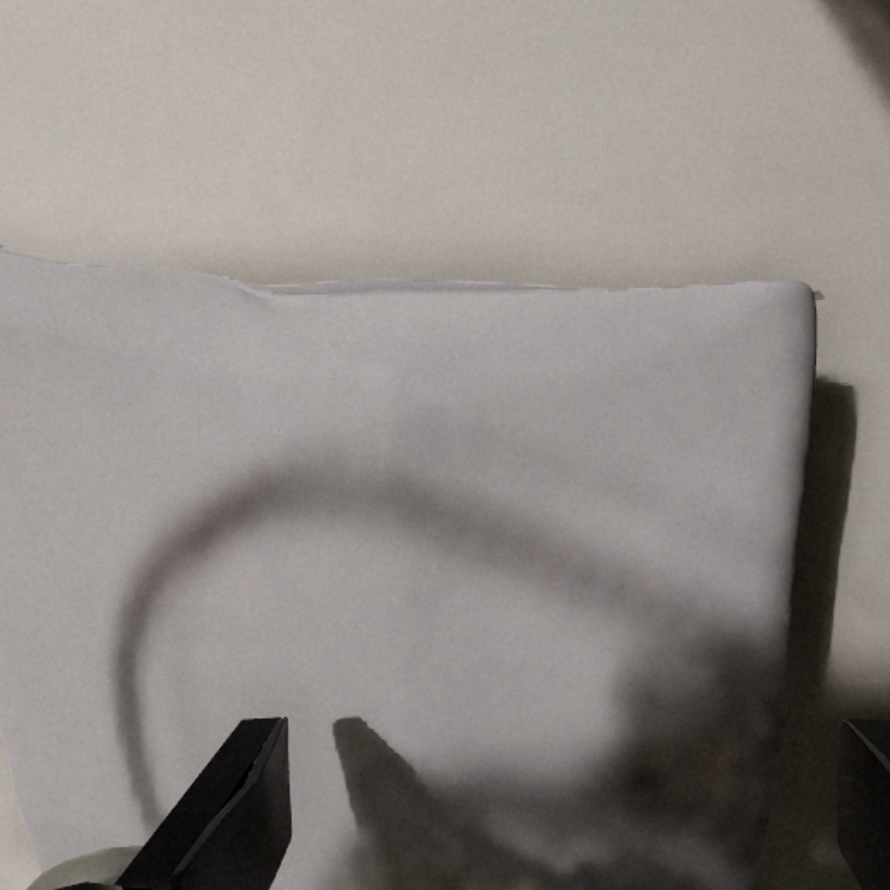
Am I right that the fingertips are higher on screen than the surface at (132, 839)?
Yes.

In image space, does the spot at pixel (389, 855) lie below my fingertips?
Yes.

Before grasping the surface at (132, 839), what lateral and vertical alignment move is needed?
You point straight at the surface at (132, 839) after moving 90 mm left and 40 mm down.

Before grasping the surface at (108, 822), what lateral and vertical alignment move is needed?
You point straight at the surface at (108, 822) after moving 96 mm left and 37 mm down.

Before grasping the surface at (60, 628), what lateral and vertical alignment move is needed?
You point straight at the surface at (60, 628) after moving 97 mm left and 10 mm up.

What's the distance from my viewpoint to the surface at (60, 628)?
In camera coordinates, the surface at (60, 628) has a depth of 151 mm.

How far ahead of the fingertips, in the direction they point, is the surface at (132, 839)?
In the pointing direction, the distance still to close between the jaws and the surface at (132, 839) is 28 mm.

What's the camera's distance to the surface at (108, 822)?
From the lens, the surface at (108, 822) is about 165 mm away.

